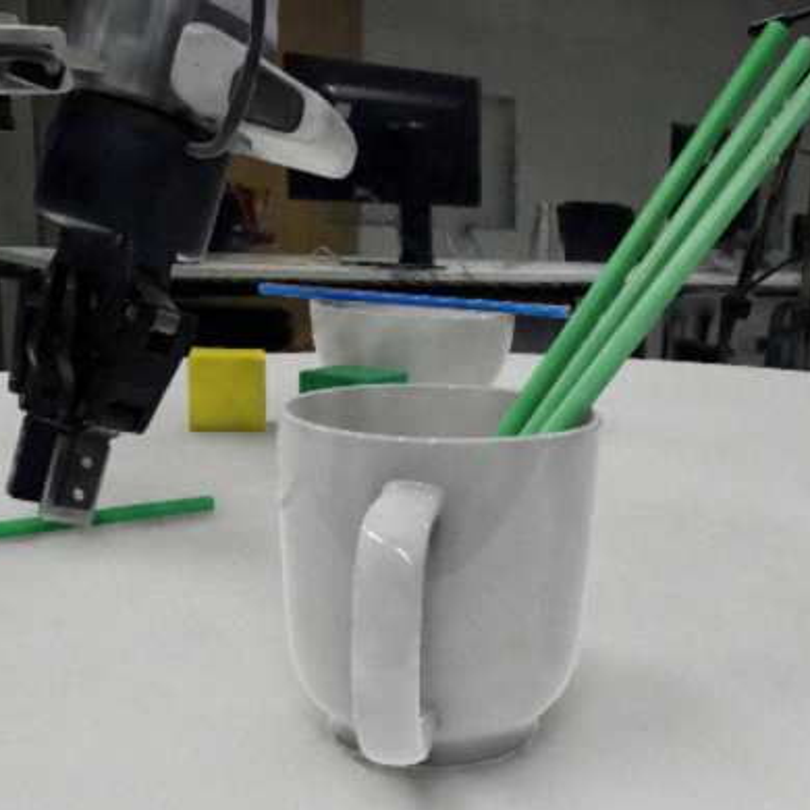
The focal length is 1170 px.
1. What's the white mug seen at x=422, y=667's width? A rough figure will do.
3 inches
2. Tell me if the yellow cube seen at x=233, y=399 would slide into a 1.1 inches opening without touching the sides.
no
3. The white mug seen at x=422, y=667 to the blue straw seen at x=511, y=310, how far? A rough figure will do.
22 inches
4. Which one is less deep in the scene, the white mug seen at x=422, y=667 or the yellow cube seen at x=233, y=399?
the white mug
